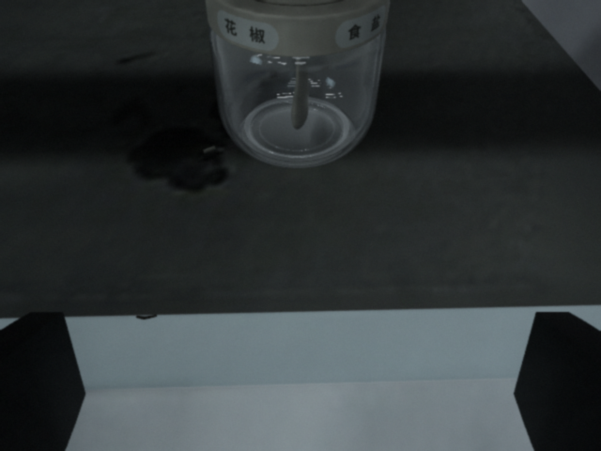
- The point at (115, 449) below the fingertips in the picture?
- yes
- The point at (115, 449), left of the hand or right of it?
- left
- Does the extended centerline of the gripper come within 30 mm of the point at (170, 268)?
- no
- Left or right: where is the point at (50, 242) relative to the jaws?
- left
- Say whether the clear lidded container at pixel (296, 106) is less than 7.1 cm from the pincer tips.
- no
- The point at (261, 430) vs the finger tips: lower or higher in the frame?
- lower
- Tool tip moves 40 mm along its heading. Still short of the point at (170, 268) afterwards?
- yes
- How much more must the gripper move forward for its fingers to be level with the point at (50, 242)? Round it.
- 4 in
